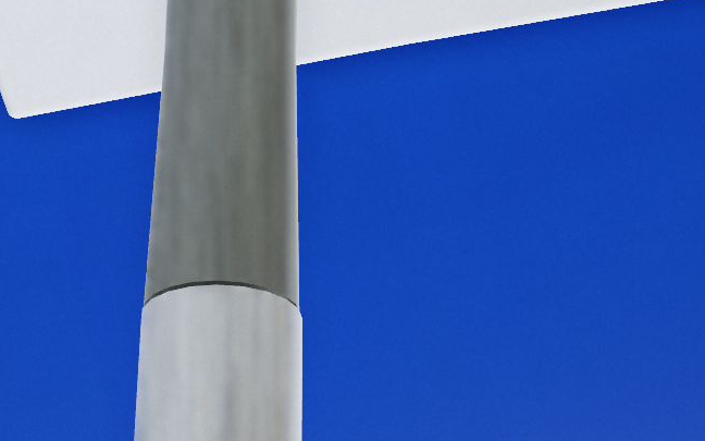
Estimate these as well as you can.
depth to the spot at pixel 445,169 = 0.142m
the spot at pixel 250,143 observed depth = 0.084m
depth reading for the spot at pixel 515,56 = 0.134m
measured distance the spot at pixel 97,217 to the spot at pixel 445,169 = 0.039m
